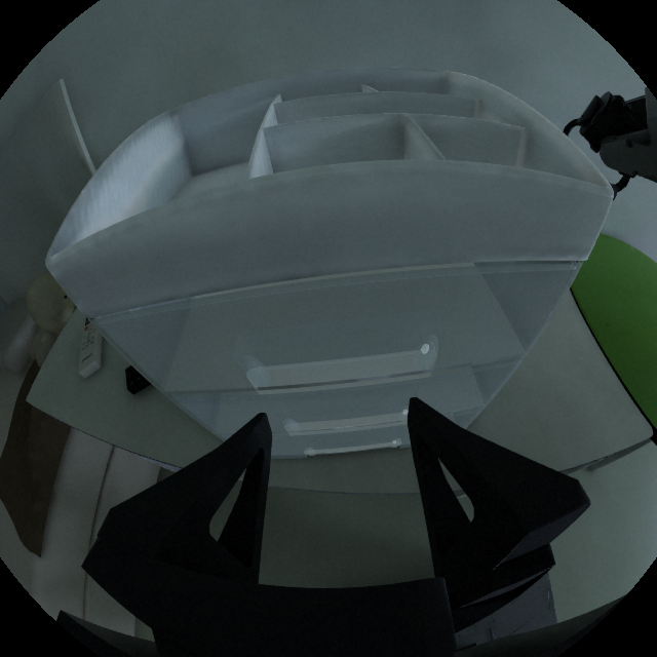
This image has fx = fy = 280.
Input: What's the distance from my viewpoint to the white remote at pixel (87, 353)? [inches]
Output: roughly 13.2 inches
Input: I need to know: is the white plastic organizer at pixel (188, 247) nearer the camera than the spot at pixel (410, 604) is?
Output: nope
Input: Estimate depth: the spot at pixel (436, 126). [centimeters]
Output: roughly 8.8 centimeters
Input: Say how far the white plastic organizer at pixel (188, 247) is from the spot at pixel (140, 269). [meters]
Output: roughly 0.020 meters
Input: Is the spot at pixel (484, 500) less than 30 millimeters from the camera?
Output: nope
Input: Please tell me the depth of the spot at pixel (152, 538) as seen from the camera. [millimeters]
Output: roughly 34 millimeters
